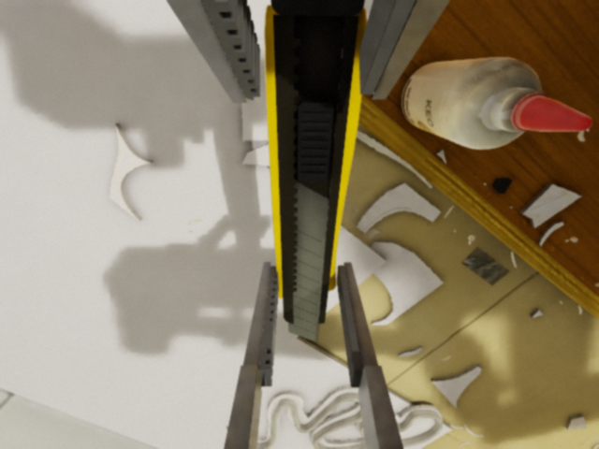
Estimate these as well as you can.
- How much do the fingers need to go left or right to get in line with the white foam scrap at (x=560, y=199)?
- About 251mm to the right.
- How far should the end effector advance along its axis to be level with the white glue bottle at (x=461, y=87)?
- 80mm forward.
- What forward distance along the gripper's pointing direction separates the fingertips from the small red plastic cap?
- Close to 40mm.
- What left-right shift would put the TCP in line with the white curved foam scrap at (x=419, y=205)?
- Probably 116mm to the right.
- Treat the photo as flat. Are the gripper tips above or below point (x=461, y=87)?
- In the photo, the gripper tips are below point (x=461, y=87).
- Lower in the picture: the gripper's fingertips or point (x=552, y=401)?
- Point (x=552, y=401) is lower in the picture.
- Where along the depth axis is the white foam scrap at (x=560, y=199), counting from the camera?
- About 297mm.
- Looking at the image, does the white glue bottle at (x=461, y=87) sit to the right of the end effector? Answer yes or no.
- Yes
